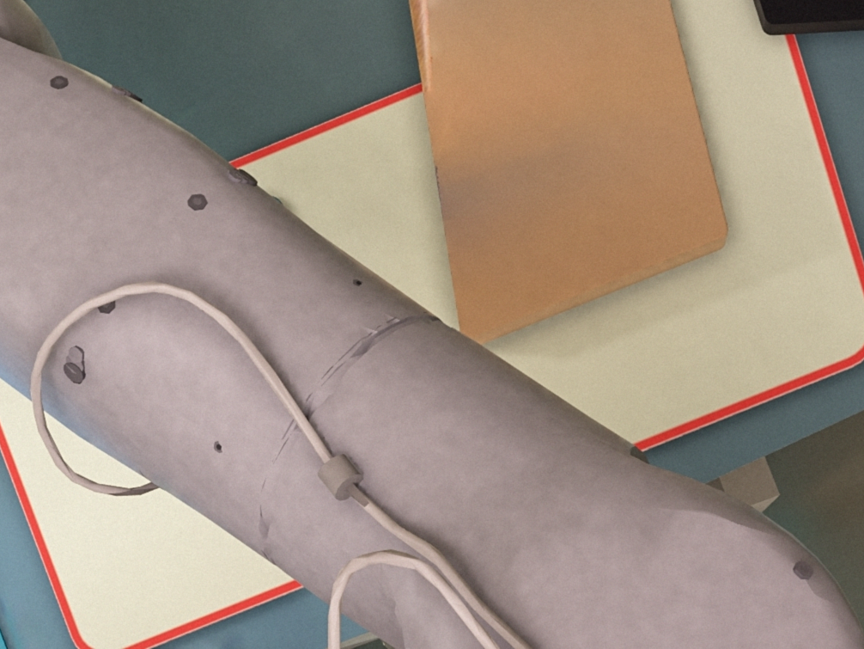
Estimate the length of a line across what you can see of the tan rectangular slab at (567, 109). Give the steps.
Real size ≈ 12.6 cm
Edges: (431, 144), (689, 78)
Size in the image = √((689 − 431)² + (144 − 78)²) = 266 px
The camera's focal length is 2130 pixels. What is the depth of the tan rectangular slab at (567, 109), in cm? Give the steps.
Distance from the camera = focal length × real size ÷ size in the image = 2130 × 12.6 ÷ 266 = 100.9 cm
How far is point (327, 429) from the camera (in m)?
0.550
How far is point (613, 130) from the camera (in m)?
1.007
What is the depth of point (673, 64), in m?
1.010
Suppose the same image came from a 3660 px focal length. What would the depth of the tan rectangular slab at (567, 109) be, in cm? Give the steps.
Distance from the camera = focal length × real size ÷ size in the image = 3660 × 12.6 ÷ 266 = 173.4 cm
